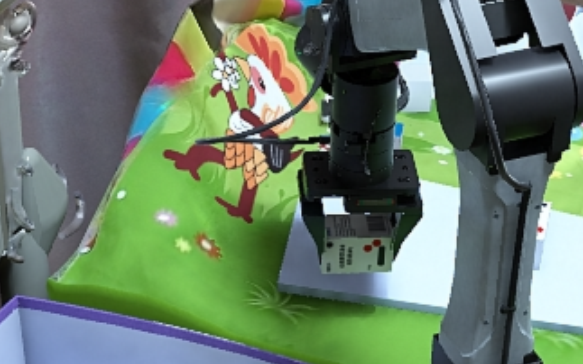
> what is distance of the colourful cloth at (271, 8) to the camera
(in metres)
Roughly 1.82 meters
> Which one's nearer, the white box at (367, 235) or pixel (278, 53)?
The white box at (367, 235)
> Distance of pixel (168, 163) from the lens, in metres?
Roughly 1.59 meters
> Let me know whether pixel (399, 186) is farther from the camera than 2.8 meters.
No
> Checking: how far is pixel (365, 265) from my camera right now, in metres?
Roughly 1.45 meters
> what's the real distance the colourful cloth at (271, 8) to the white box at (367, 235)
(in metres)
Roughly 0.47 meters
